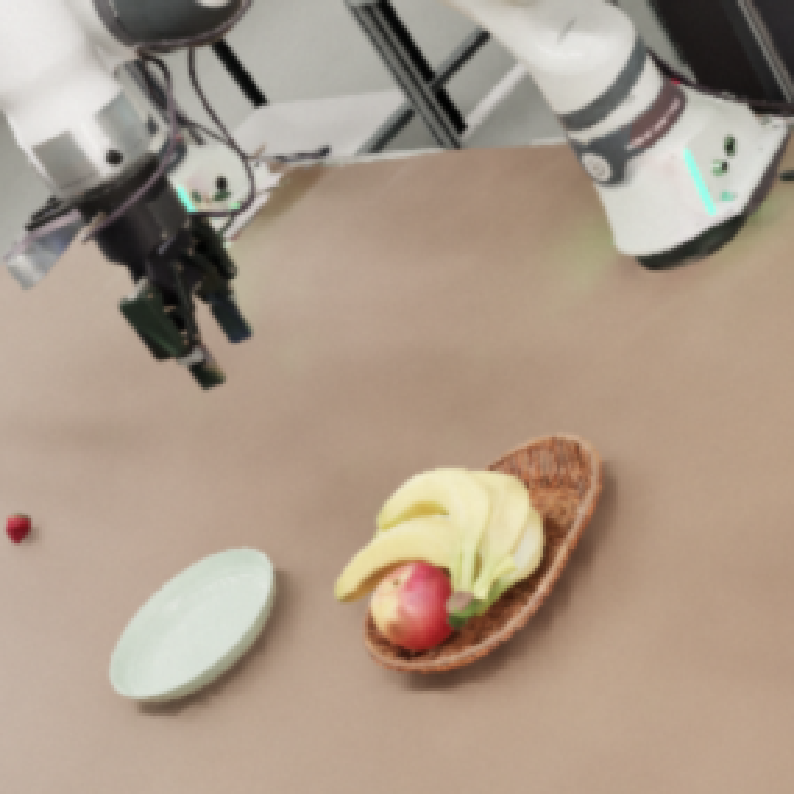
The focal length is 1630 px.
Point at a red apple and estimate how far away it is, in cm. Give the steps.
Location: (402, 608)
Endpoints: (412, 562), (412, 649)
Apparent size = 649 - 562 = 87 px
Actual size ≈ 7.4 cm
Distance from the camera = focal length * actual size / apparent size = 1630 * 7.4 / 87 = 138.6 cm
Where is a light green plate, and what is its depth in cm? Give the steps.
Location: (160, 653)
Endpoints: (127, 696), (265, 557)
Apparent size = sqrt((265 - 127)^2 + (696 - 557)^2) = 196 px
Actual size ≈ 19.5 cm
Distance from the camera = focal length * actual size / apparent size = 1630 * 19.5 / 196 = 162.2 cm
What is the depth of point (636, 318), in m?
1.679
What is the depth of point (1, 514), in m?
2.187
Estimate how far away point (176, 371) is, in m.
2.226
